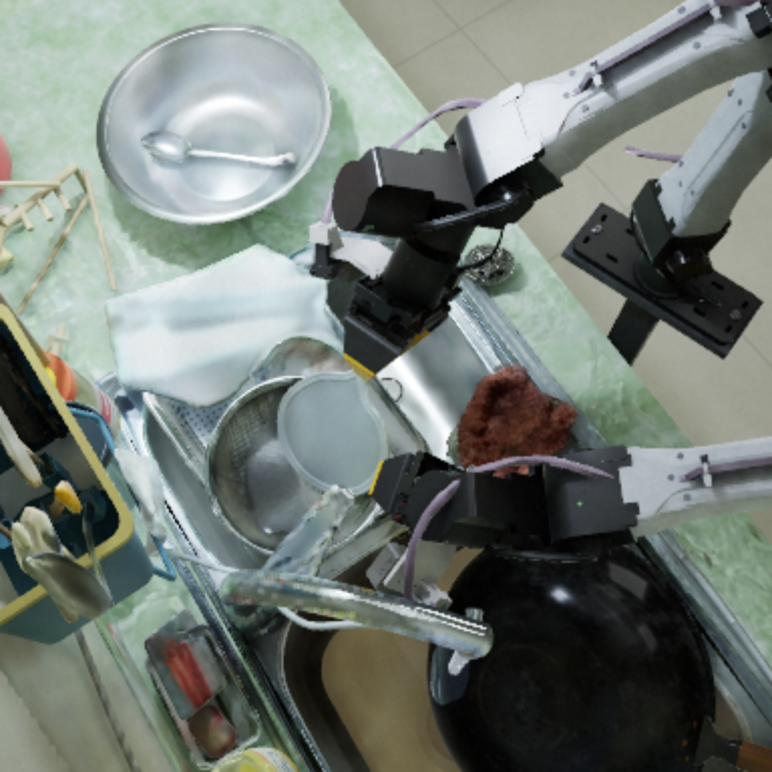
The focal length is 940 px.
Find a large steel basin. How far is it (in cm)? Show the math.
Position in the image: (244, 89)
Edge pixels: (96, 122), (331, 122)
Size in the image = 331 - 96 = 235 px
Physical size ≈ 25.9 cm
Depth = focal length * physical size / size in the image = 940 * 25.9 / 235 = 103.6 cm
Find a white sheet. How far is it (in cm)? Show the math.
Position in the image: (216, 308)
Edge pixels: (116, 369), (327, 291)
Size in the image = sqrt((327 - 116)^2 + (369 - 291)^2) = 225 px
Physical size ≈ 23.8 cm
Depth = focal length * physical size / size in the image = 940 * 23.8 / 225 = 99.4 cm
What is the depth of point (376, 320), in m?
0.84
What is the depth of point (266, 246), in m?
1.08
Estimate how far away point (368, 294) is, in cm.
81.3
